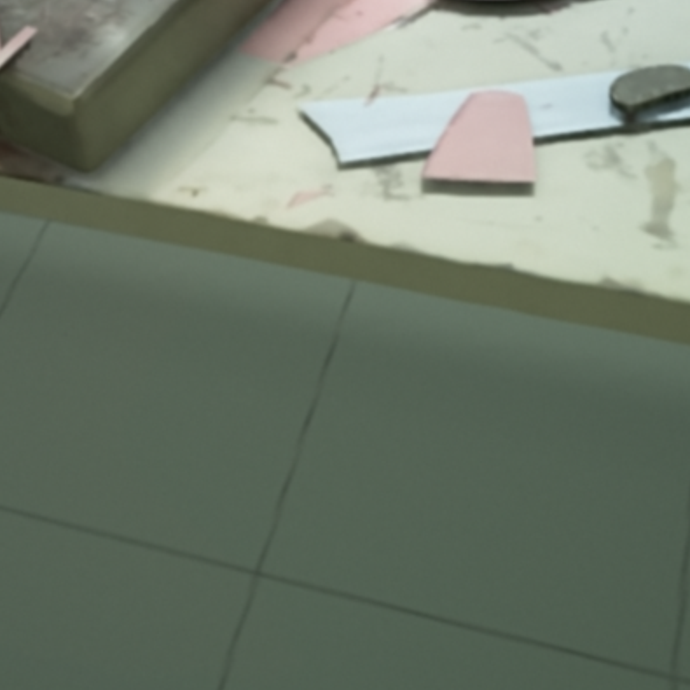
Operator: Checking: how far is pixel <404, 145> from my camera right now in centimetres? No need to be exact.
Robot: About 63 cm
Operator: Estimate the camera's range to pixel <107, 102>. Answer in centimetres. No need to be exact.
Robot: About 61 cm
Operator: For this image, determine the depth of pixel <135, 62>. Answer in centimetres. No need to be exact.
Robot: About 61 cm
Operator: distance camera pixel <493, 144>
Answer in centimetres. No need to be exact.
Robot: About 62 cm
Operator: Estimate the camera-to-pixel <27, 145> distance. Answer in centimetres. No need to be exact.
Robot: About 63 cm
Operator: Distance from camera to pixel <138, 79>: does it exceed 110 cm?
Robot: No
